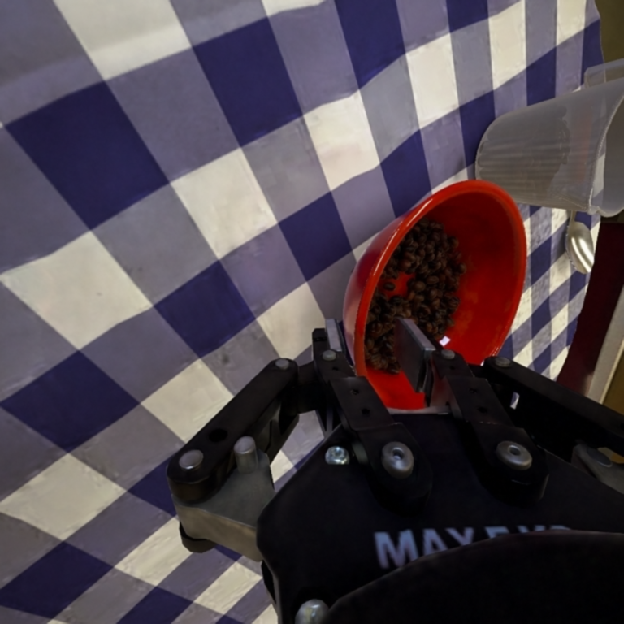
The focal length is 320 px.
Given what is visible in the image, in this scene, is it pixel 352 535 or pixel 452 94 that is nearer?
pixel 352 535

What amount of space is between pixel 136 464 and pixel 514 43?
389 millimetres

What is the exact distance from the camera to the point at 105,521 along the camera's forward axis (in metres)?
0.190

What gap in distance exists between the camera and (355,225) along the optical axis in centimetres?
21.5

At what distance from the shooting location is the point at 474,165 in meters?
0.255

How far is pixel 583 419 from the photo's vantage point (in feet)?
0.299

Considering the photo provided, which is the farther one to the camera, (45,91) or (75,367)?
(75,367)

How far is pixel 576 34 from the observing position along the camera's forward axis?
0.878 feet

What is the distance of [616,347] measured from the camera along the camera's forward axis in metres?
0.644

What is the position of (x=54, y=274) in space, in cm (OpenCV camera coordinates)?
(-11.4, -1.7, 14.1)

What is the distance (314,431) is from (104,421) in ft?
0.485

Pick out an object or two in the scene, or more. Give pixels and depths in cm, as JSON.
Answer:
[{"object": "spoon", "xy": [581, 244], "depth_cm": 37.4}]

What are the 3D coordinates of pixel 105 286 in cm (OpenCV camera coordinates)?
(-9.9, -1.2, 15.2)

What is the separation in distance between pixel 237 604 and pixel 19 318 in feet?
0.971

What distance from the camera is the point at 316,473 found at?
2.95 inches

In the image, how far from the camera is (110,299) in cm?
15.5

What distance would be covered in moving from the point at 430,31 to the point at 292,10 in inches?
3.81

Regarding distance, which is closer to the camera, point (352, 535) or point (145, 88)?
point (352, 535)
